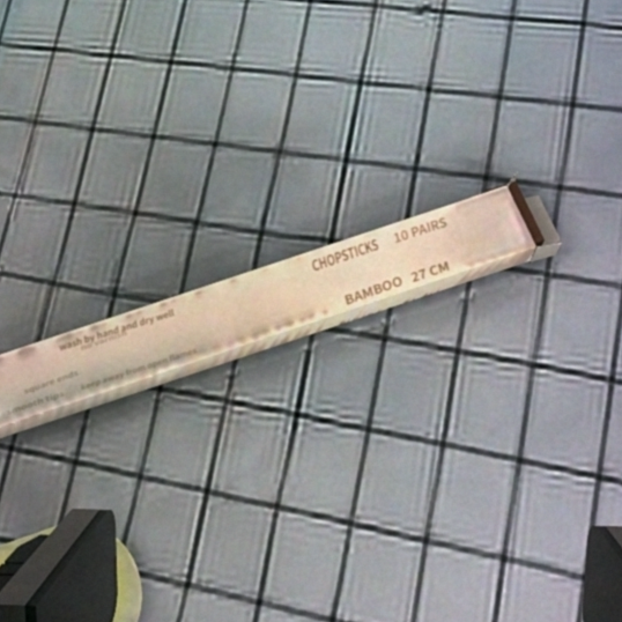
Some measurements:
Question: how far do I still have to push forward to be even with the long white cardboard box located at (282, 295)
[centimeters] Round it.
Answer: 26 cm

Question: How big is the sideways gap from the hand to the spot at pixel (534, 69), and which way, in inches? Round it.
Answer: right by 4 in

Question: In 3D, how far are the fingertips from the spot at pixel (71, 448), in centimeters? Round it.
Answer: 31 cm

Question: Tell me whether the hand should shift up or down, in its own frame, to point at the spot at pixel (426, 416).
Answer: down

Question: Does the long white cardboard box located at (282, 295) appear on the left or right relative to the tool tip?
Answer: left

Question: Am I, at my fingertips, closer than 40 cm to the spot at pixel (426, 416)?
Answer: yes

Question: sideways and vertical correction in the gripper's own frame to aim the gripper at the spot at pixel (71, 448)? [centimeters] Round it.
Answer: left by 15 cm, then down by 7 cm

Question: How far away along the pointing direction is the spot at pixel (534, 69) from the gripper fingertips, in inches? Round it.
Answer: 12 in

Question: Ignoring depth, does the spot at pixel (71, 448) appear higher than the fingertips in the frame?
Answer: yes

